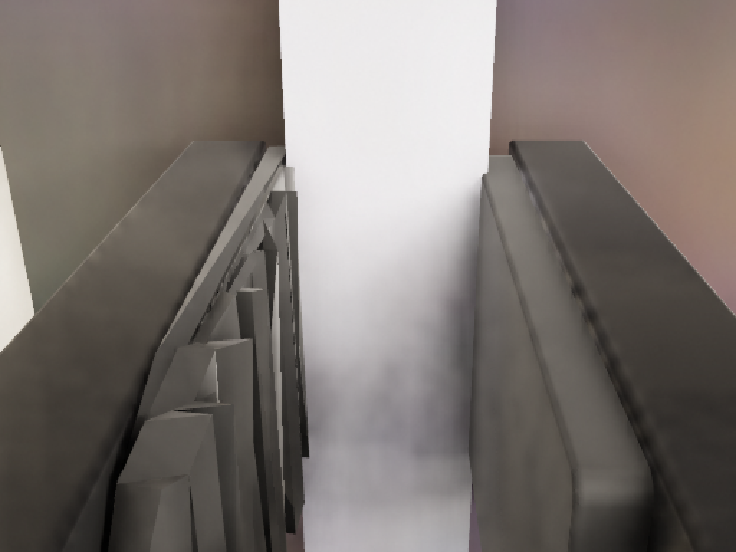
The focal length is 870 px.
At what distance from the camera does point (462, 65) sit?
0.066m

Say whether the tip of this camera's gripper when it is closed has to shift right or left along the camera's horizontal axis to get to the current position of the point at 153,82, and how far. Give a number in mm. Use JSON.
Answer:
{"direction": "left", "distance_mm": 26}

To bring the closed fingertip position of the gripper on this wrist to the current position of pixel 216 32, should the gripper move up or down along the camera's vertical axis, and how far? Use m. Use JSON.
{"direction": "up", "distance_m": 0.028}

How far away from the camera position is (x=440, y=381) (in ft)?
0.253

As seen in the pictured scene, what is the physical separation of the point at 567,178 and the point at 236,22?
46 millimetres

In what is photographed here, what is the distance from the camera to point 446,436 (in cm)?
7.9

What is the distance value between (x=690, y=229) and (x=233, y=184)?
6.1cm

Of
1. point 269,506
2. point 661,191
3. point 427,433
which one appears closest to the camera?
point 269,506

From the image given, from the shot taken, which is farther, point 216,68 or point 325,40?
point 216,68

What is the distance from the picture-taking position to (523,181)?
0.218 ft

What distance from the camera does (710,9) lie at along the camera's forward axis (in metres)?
0.092

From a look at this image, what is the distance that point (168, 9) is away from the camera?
9.3 cm

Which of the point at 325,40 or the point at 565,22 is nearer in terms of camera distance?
the point at 325,40

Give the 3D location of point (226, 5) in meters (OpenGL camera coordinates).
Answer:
(-0.015, 0.029, -0.093)

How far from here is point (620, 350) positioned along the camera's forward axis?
4.1 cm

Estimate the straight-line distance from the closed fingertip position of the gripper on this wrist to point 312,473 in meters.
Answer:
0.018

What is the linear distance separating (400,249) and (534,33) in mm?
36

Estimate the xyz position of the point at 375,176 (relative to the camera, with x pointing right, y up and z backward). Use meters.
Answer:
(0.001, 0.008, -0.069)

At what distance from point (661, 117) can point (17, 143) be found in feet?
0.240

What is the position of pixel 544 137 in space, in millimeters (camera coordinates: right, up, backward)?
(20, 16, -98)

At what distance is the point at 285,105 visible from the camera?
67 mm

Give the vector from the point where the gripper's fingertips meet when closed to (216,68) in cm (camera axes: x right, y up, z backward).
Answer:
(-1.8, 2.5, -1.6)

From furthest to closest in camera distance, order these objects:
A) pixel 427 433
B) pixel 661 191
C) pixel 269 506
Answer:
pixel 661 191 > pixel 427 433 > pixel 269 506

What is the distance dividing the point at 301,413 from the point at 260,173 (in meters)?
0.023

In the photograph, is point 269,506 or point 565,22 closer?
point 269,506

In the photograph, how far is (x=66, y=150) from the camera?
100 mm
